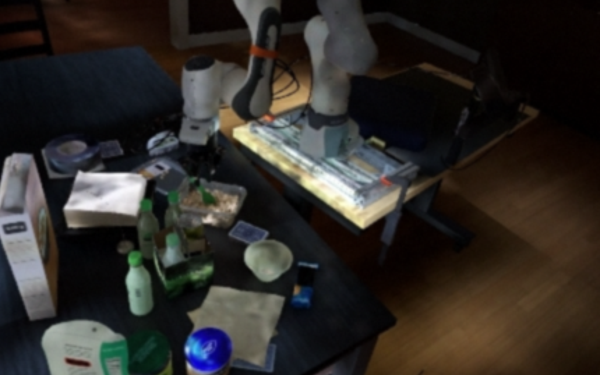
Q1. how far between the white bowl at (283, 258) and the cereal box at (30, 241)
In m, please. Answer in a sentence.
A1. Measured in 3D, the distance from the white bowl at (283, 258) to the cereal box at (30, 241) is 0.546 metres.

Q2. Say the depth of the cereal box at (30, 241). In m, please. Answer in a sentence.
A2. The distance from the camera to the cereal box at (30, 241) is 0.838 metres.

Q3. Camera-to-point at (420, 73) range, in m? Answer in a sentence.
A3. The depth of the point at (420, 73) is 2.176 metres.

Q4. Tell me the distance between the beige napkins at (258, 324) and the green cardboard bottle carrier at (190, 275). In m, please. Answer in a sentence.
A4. A string stretched from the beige napkins at (258, 324) to the green cardboard bottle carrier at (190, 275) would measure 0.187 metres.

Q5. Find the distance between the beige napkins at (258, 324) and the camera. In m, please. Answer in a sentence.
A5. The distance from the camera to the beige napkins at (258, 324) is 1.009 metres.

